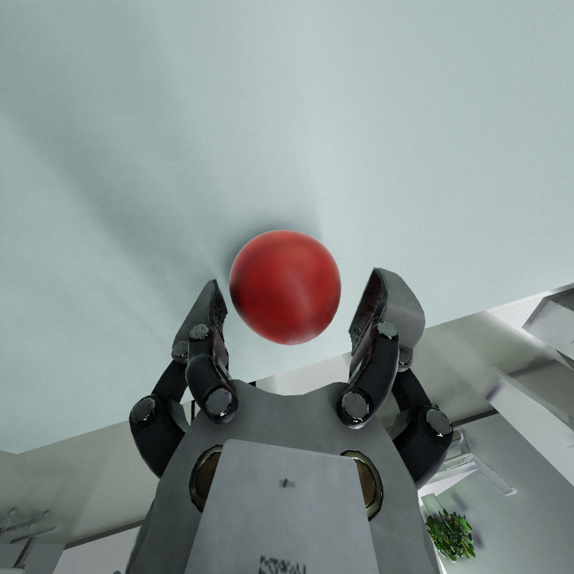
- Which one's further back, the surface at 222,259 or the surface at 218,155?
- The surface at 222,259.
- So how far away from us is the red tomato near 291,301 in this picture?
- 9.5 centimetres.
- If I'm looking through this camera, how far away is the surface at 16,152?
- 9.4 centimetres.
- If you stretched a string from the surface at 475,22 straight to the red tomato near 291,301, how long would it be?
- 17.5 centimetres.
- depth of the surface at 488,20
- 9.8 centimetres.
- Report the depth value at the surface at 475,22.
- 9.8 centimetres.
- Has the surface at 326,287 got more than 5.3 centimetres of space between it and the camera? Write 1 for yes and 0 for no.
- 1
